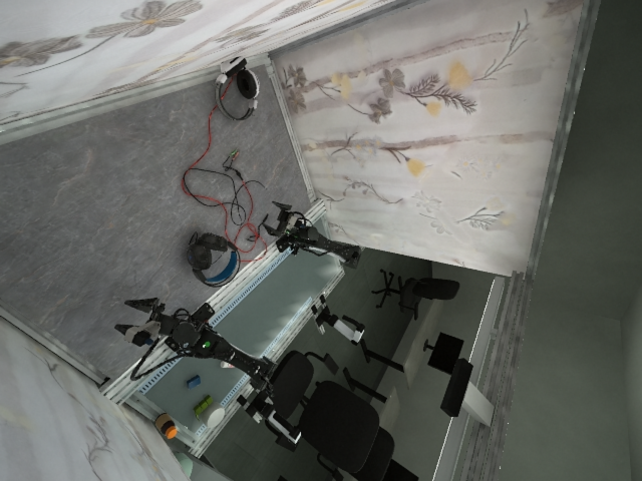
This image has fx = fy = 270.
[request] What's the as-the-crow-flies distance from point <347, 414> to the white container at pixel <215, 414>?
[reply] About 49.9 inches.
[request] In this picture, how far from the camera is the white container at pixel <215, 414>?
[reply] About 45.3 inches.
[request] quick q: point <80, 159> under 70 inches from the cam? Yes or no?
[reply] Yes.
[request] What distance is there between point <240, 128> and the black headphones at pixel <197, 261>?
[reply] About 22.0 inches.
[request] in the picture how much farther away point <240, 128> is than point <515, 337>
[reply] About 6.7 inches.
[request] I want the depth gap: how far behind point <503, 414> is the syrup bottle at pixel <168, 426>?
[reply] About 8.1 inches.
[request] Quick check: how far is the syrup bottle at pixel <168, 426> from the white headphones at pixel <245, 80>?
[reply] About 51.9 inches.
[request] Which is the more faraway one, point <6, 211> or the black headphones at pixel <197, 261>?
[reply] The black headphones at pixel <197, 261>.
